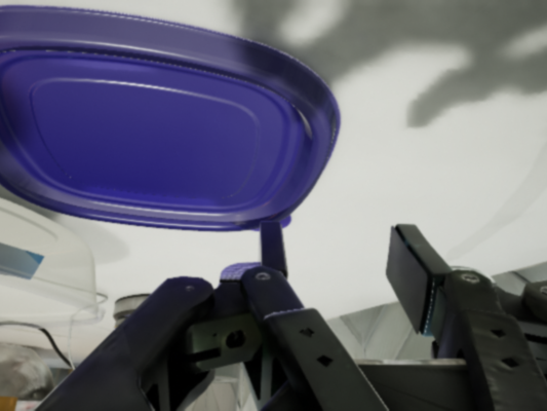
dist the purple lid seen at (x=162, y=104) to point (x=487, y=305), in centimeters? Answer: roughly 14.5 cm
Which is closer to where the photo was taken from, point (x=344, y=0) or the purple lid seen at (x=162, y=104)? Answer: point (x=344, y=0)
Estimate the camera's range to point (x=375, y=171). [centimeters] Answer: roughly 24.8 cm
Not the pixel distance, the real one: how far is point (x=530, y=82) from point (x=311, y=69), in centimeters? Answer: roughly 8.4 cm
